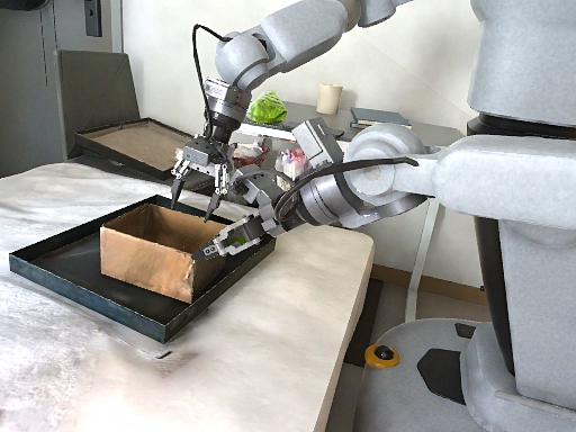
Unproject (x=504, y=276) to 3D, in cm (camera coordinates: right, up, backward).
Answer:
(32.9, -9.2, -69.1)

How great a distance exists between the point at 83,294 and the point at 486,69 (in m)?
0.70

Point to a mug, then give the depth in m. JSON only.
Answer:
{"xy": [330, 105], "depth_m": 1.438}

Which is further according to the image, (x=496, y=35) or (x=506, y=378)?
(x=506, y=378)

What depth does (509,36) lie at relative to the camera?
0.59m

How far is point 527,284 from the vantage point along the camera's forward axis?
675 millimetres

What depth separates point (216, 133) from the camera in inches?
32.13

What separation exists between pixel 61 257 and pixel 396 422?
67.9 centimetres

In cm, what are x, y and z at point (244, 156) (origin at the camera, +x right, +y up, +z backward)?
(-14.0, 19.1, -147.0)

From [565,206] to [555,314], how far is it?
348 mm

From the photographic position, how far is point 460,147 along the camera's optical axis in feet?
1.45

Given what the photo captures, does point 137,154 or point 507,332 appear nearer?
point 507,332

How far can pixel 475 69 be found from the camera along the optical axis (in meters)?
0.67

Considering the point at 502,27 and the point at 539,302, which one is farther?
the point at 539,302

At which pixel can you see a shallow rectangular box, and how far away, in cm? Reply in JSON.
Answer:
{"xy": [132, 142], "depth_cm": 157.1}

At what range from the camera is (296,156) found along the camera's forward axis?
152.5 cm

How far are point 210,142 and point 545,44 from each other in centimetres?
52.4

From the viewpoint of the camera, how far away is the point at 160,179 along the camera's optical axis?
1.37 meters

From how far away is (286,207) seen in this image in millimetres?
575
